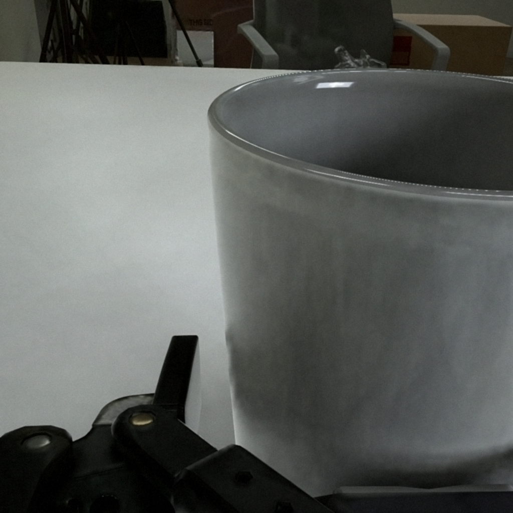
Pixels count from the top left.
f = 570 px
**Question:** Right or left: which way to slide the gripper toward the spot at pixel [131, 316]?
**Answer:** left

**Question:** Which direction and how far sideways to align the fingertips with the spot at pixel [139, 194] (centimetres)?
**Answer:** left 10.5

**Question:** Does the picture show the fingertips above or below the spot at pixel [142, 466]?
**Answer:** above

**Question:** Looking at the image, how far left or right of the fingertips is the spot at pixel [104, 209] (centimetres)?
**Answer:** left 12.4

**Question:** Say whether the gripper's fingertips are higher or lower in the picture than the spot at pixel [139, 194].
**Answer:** lower

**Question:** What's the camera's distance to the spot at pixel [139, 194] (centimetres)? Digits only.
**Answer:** 39.8

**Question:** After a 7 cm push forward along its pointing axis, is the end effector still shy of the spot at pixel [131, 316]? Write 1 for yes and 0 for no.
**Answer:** 1

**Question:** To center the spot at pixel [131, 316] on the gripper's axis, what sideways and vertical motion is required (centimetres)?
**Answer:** left 8.4 / down 3.2

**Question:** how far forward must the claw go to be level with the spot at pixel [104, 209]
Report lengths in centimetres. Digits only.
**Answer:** 21.6

